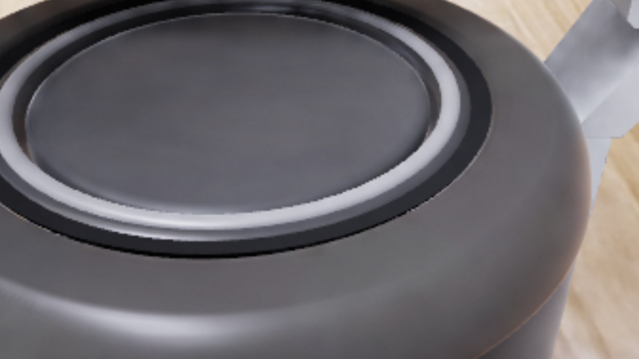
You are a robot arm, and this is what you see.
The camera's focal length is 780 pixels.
What distance separates the spot at column 61, row 249 from the spot at column 489, row 50?
a. 14.4 centimetres
b. 3.4 centimetres
c. 8.9 centimetres
d. 5.5 centimetres
d. 5.5 centimetres
The spot at column 217, row 97 is how far from the camera?
a. 4.8 centimetres
b. 8.5 centimetres
b. 8.5 centimetres
How far from the camera would you say the spot at column 19, row 173 is?
a. 3.8 centimetres
b. 1.1 centimetres
c. 7.1 centimetres
d. 2.0 centimetres
c. 7.1 centimetres
which one closer to camera, the spot at column 135, row 274 or the spot at column 489, row 50?
a. the spot at column 489, row 50
b. the spot at column 135, row 274
b. the spot at column 135, row 274
Now determine: the spot at column 61, row 249 or the spot at column 626, row 164, which is farther from the camera?
a. the spot at column 626, row 164
b. the spot at column 61, row 249
a. the spot at column 626, row 164
